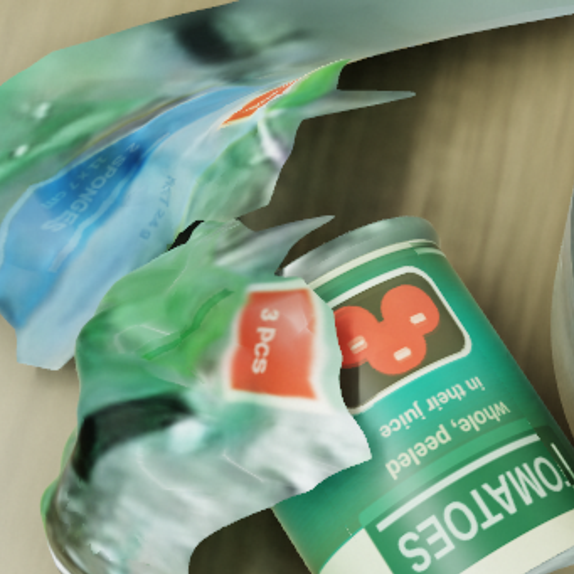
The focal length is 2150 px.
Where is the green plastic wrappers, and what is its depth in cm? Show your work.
Pixel: (165, 419)
Edges: (45, 536), (324, 301)
Apparent span = √((324 - 45)² + (536 - 301)²) = 365 px
Real span ≈ 5.7 cm
Depth = focal length · real span / apparent span = 2150 · 5.7 / 365 = 33.6 cm
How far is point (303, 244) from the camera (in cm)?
37.9
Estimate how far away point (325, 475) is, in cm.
31.4
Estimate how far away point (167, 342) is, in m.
0.329
